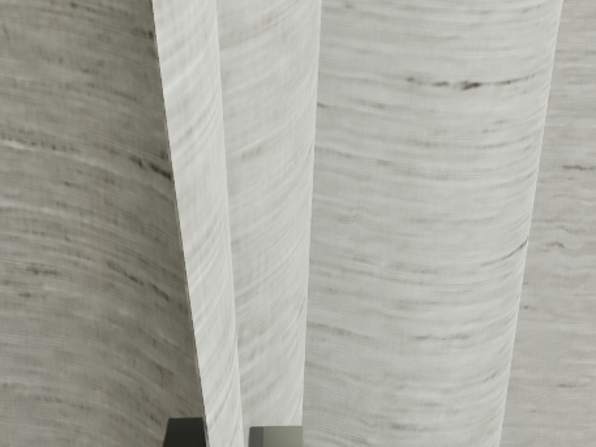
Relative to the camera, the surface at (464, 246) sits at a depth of 31.2 cm.
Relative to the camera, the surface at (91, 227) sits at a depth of 24.4 cm.
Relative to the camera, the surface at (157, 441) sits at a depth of 27.2 cm.
